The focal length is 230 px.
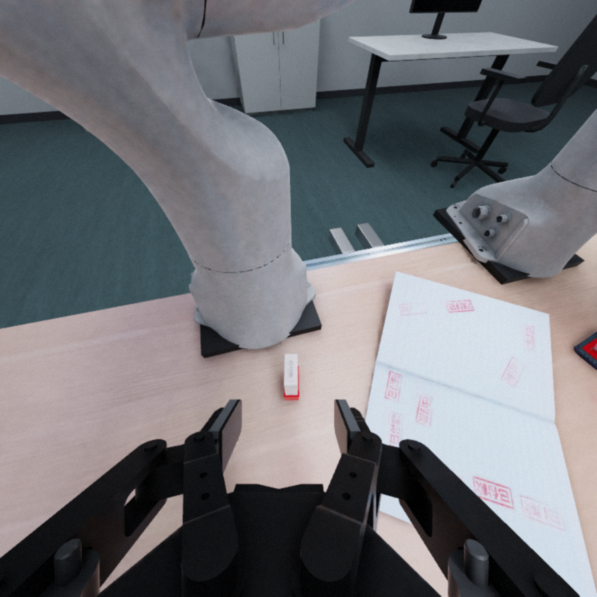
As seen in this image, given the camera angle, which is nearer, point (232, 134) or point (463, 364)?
point (232, 134)

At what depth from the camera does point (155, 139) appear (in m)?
0.115

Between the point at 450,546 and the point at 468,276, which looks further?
the point at 468,276

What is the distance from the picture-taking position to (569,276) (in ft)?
1.353

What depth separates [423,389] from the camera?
0.963 ft

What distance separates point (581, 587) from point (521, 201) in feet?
1.485

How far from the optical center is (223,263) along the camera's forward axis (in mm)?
201

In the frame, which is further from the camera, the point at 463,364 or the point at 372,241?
the point at 372,241

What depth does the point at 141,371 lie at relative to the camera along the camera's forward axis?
12.13 inches

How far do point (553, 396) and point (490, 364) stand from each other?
0.241 ft

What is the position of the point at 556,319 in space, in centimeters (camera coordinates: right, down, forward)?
(40.7, 3.2, 36.1)

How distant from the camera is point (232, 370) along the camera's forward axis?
311 millimetres

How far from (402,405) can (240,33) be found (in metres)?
0.359

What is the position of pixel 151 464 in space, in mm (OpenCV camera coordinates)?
(-58, 65, 90)

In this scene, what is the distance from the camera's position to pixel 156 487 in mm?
94

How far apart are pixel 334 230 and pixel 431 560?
515mm

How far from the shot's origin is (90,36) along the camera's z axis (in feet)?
0.267
